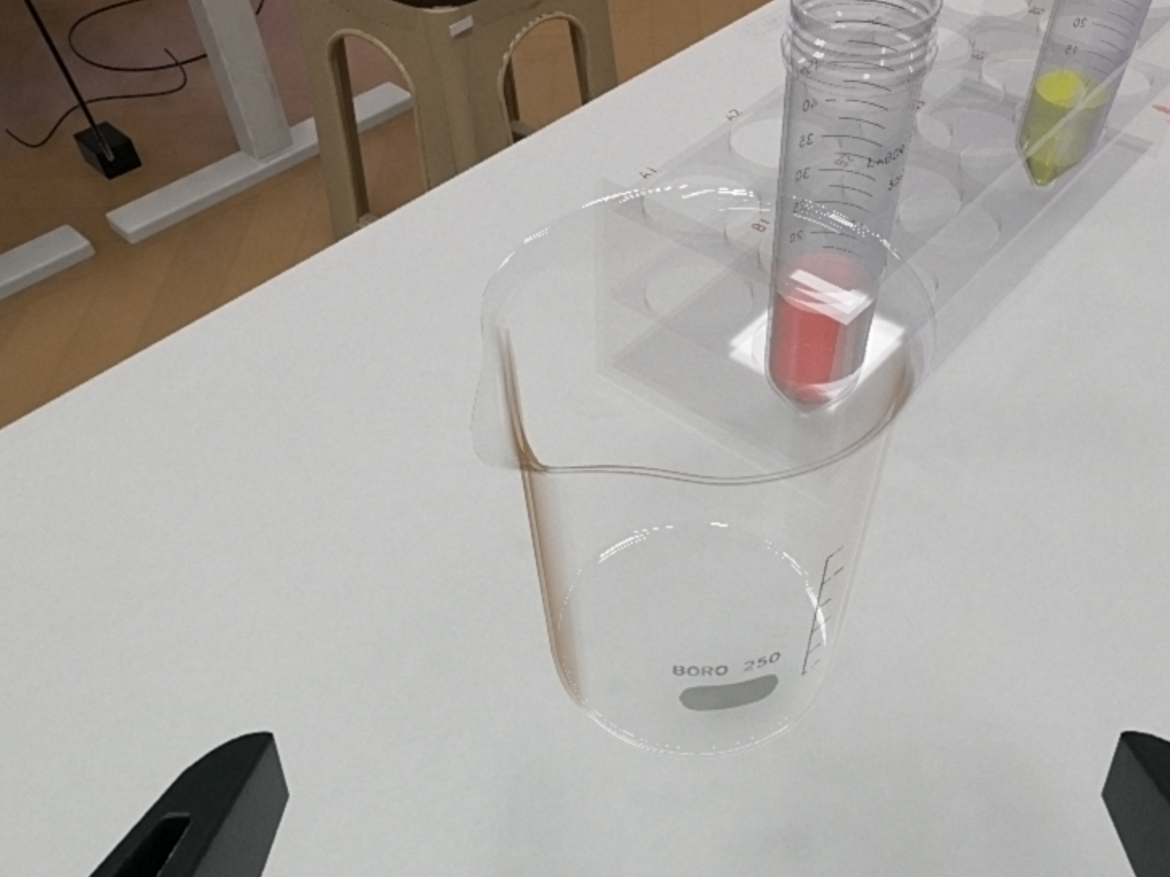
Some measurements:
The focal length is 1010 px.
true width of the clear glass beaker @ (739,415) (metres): 0.072
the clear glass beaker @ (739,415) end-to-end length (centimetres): 11.4
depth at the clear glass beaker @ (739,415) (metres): 0.235
